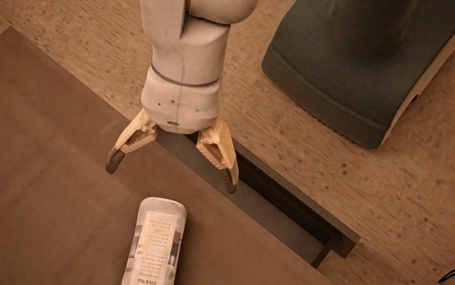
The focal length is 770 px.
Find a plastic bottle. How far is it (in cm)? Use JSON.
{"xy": [159, 255], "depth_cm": 94.7}
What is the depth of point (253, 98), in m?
2.05
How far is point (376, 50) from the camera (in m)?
1.72
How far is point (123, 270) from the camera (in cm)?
99.9
